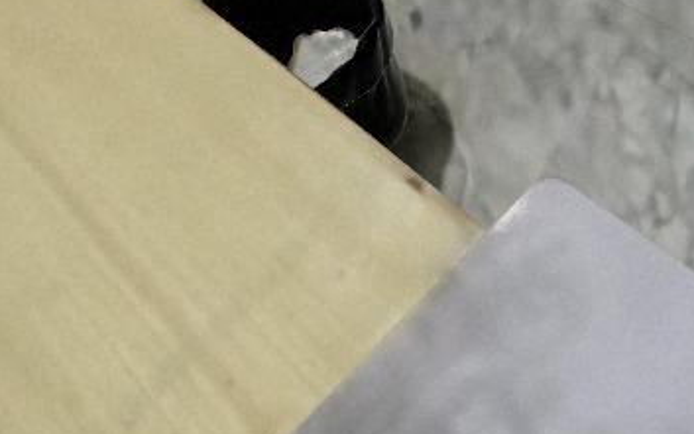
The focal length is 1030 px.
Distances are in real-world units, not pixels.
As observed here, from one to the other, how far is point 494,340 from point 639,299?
0.290ft

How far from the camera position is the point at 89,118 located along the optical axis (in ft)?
2.889

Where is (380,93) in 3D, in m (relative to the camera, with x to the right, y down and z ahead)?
(0.050, -0.187, 1.536)

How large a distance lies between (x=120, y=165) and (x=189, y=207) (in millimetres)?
88

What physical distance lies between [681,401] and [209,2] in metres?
1.207

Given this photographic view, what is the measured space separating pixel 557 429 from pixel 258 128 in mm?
346

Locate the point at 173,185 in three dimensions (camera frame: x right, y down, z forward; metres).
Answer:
(-0.135, -0.025, 0.804)

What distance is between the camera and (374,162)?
741mm

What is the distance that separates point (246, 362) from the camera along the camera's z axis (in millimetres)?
698

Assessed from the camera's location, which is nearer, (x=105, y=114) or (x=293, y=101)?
(x=293, y=101)

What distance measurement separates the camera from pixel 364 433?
0.620 metres

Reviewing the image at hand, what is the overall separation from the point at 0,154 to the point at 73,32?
5.33 inches

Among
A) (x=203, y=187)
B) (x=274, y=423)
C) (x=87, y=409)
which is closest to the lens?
(x=274, y=423)

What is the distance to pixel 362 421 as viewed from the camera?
624mm

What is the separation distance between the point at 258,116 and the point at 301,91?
40 millimetres

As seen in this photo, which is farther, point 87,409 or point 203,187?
point 203,187

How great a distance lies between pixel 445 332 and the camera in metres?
0.632

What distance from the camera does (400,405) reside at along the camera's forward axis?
620 mm

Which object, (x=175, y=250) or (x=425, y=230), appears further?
(x=175, y=250)

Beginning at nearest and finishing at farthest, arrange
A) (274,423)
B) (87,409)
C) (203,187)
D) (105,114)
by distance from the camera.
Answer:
(274,423) → (87,409) → (203,187) → (105,114)

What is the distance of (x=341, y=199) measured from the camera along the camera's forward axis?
736 millimetres

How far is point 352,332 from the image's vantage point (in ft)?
2.225

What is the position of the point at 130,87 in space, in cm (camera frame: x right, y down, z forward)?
(-18.6, -11.2, 88.1)
